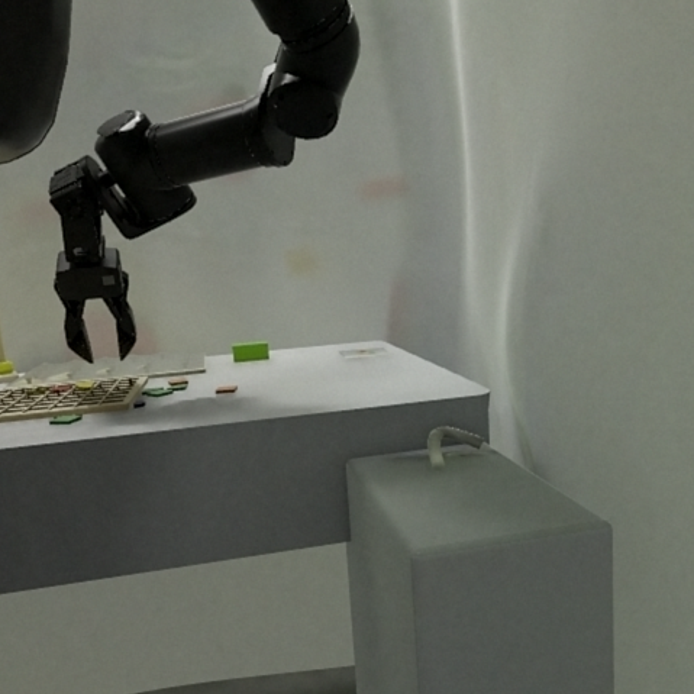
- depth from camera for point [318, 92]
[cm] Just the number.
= 71.6
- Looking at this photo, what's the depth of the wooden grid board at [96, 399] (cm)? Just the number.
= 95.7
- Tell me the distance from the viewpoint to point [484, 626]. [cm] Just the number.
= 56.9
